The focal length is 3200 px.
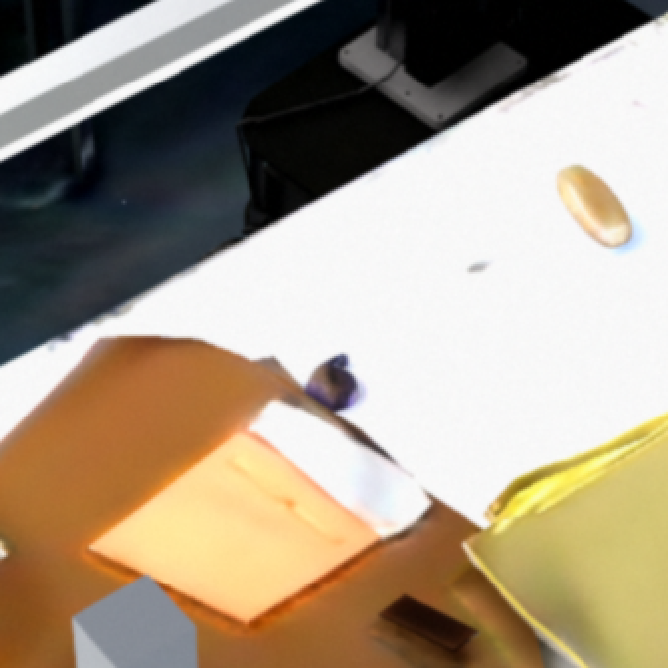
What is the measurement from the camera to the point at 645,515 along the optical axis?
304.4 centimetres

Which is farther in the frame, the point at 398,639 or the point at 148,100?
the point at 148,100

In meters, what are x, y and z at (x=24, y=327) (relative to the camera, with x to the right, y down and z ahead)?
(-0.415, -0.009, 4.296)

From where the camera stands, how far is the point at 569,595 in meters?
2.97

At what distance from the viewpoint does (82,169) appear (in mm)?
4462

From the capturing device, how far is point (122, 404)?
3169 mm

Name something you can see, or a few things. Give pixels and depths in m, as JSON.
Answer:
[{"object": "pale orange card", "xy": [287, 533], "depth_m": 3.042}]

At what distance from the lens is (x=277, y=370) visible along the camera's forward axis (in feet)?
10.55

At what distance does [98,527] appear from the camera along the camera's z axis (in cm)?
306.4

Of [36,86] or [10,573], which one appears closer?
[36,86]

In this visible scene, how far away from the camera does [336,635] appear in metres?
2.94

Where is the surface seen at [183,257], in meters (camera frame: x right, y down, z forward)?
(-0.206, -0.105, 4.384)

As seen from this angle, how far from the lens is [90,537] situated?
3053 millimetres

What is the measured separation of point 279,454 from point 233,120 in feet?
4.94

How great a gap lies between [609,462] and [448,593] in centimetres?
22.5

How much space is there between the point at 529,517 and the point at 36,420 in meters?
0.51

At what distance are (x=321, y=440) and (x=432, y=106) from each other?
1.07 metres

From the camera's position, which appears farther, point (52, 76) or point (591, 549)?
point (591, 549)
